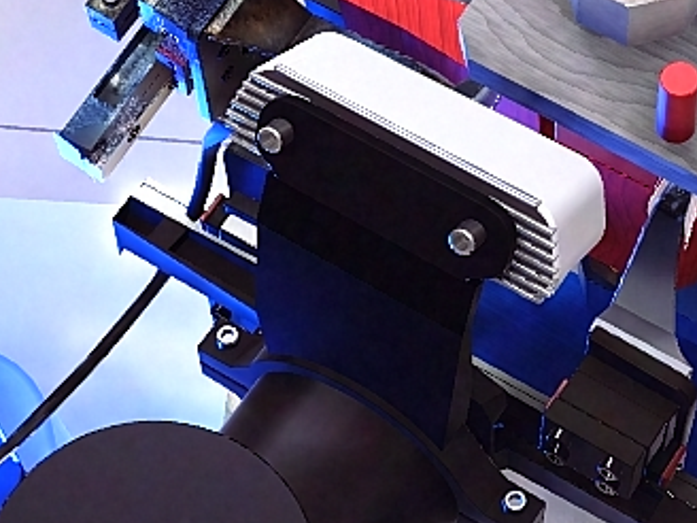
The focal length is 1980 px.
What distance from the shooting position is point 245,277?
0.486 metres

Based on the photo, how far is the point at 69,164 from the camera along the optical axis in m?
1.541

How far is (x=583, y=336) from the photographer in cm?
63.0

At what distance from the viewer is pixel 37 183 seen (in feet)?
5.042

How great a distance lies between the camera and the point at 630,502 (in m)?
0.451

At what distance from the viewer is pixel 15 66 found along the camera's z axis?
1584 millimetres

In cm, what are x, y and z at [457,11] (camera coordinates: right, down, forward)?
(3.0, -7.0, 55.1)

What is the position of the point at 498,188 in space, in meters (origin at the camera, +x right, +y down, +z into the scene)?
(0.029, -0.014, 0.381)

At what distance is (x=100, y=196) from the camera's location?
152.6cm

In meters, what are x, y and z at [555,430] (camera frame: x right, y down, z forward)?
(0.046, 0.037, 0.438)

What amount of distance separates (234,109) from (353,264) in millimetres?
41

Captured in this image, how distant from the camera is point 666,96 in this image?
438mm

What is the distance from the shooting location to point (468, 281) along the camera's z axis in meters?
0.391
